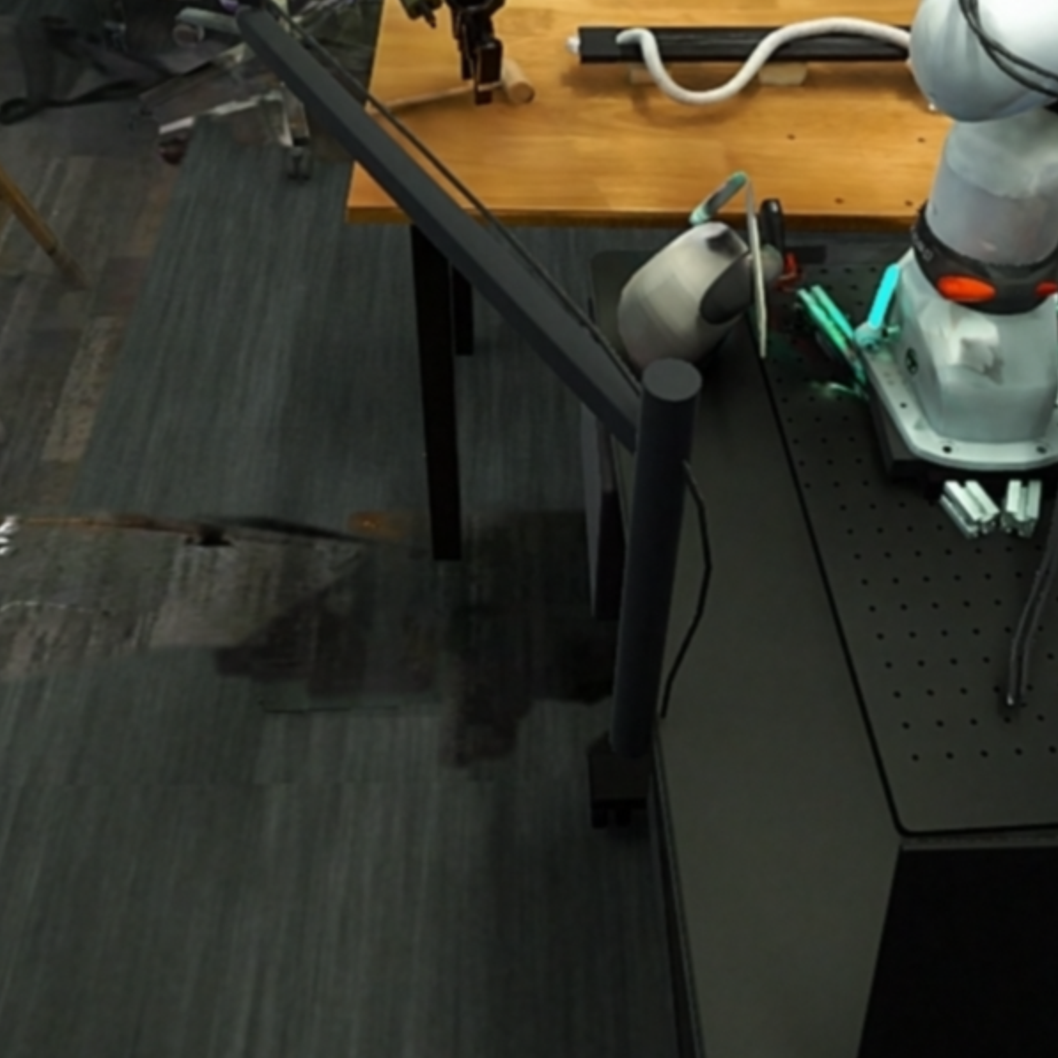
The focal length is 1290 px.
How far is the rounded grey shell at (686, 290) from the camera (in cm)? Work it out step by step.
Real size ≈ 15.1 cm
Edges: (618, 318), (777, 253)
Apparent size = √((777 - 618)² + (318 - 253)²) = 172 px
Distance from the camera = focal length × real size / apparent size = 1290 × 15.1 / 172 = 113.2 cm
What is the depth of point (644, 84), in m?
1.64
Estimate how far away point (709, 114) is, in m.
1.60
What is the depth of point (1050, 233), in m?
1.04
